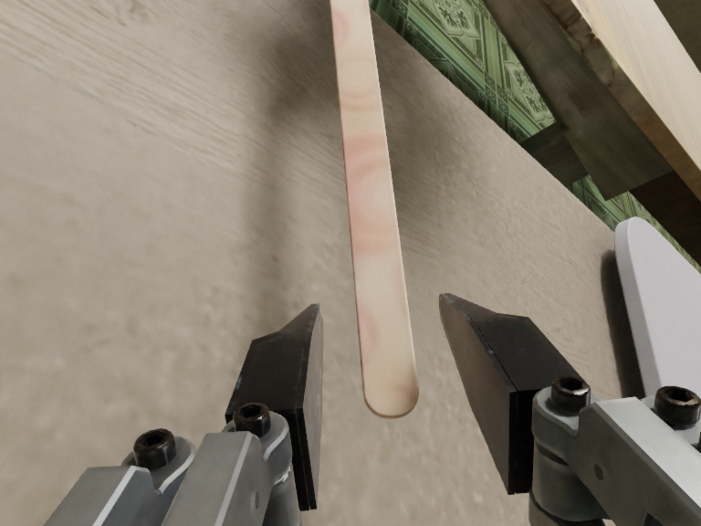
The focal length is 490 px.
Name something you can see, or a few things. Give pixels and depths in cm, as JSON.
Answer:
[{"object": "flat stick", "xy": [381, 343], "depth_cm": 13.0}]

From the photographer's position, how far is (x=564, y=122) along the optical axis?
0.552 meters

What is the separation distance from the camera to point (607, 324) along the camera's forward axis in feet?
1.148

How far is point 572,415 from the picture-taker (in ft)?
0.226

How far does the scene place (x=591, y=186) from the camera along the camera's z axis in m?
1.295

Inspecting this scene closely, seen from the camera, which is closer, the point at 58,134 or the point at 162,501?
the point at 162,501

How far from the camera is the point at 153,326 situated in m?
0.139

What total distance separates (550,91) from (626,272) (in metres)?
0.253

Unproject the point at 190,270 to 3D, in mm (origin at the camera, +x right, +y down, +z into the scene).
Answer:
(-50, 2, 153)

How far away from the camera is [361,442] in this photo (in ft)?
0.563

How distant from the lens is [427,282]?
0.756ft

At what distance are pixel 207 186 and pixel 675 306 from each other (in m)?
0.370

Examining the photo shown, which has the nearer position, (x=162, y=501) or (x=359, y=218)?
(x=162, y=501)

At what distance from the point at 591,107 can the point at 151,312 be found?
1.754 ft

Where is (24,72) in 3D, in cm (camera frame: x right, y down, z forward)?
(-9.4, -5.5, 14.2)

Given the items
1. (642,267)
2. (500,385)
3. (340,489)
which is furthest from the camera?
(642,267)

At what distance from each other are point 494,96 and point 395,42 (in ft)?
2.801

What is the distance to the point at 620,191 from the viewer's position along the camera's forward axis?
63.2 cm
